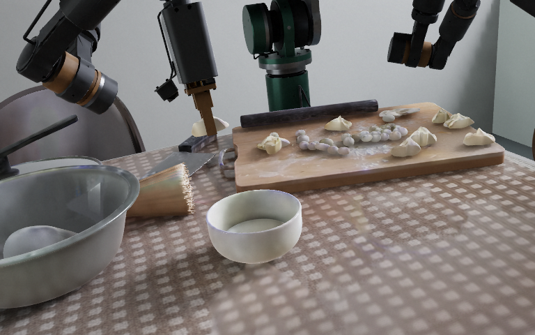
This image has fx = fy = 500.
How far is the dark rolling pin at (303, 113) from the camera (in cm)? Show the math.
Real size ≈ 26.3 cm
Edges: (240, 121), (378, 105)
Size in the image = √((378 − 240)² + (121 − 105)²) = 139 px
Distance = focal length × real size ÷ size in the image = 500 × 26.3 ÷ 139 = 94.6 cm
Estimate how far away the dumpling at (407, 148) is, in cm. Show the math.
Real size ≈ 3.5 cm
Edges: (395, 156), (416, 143)
Size in the image = √((416 − 395)² + (156 − 143)²) = 25 px
Distance = focal length × real size ÷ size in the image = 500 × 3.5 ÷ 25 = 70.0 cm
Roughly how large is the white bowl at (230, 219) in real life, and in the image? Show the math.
Real size ≈ 10.2 cm
Edges: (207, 226), (301, 226)
Size in the image = 301 − 207 = 94 px
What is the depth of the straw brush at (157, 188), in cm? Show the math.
Real size ≈ 6.0 cm
Edges: (156, 173), (161, 216)
Size in the image = √((161 − 156)² + (216 − 173)²) = 43 px
Distance = focal length × real size ÷ size in the image = 500 × 6.0 ÷ 43 = 69.8 cm
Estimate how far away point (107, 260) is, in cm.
56.6
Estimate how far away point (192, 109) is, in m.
2.296
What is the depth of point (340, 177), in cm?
72.1
